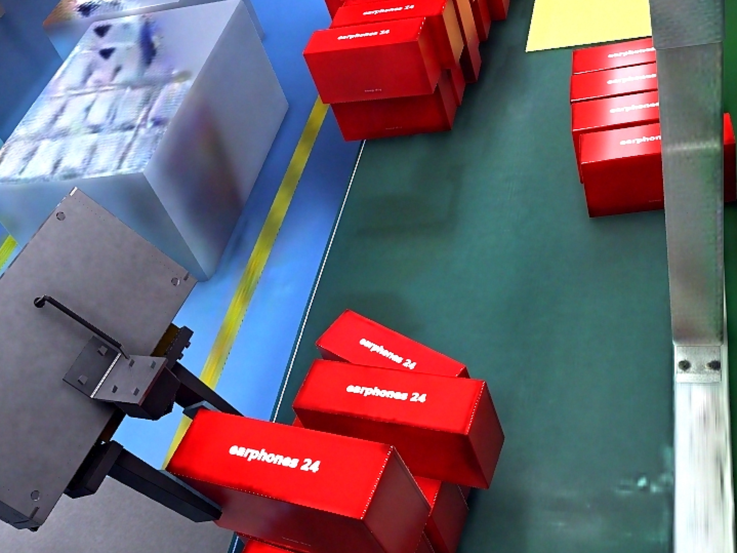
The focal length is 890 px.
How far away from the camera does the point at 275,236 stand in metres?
1.884

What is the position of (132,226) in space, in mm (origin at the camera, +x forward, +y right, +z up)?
(1764, -467, 99)

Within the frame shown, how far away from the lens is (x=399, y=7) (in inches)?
35.24

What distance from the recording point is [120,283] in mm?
468

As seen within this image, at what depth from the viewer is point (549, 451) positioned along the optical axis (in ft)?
2.125

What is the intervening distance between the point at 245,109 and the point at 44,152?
0.451m

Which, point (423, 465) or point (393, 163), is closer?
point (423, 465)

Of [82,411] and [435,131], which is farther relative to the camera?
[435,131]

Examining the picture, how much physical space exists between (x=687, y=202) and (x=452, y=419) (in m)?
0.207

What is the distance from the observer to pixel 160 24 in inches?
80.47

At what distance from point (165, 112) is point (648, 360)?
1.305 metres

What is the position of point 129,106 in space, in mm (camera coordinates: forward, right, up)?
(1825, -489, 349)

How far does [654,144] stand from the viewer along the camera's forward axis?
2.436 feet

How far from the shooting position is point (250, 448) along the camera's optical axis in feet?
1.500

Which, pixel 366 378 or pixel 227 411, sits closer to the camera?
pixel 227 411

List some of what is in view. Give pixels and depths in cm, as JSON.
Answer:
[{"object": "red box", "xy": [246, 479], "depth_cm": 44.5}, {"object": "grey metal post", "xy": [687, 43], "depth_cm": 49.2}]

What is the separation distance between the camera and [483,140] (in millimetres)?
919

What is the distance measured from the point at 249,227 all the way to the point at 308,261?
0.205m
